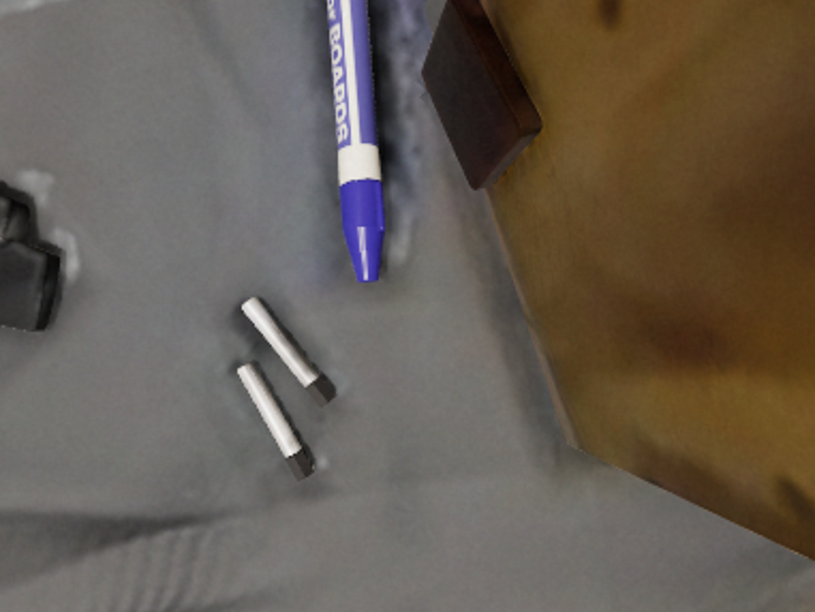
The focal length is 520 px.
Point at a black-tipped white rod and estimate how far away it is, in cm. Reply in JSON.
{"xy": [304, 467], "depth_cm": 17.9}
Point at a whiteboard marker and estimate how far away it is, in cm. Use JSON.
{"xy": [351, 88], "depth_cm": 17.6}
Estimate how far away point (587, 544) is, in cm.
18.1
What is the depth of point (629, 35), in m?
0.10
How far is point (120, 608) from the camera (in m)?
0.17
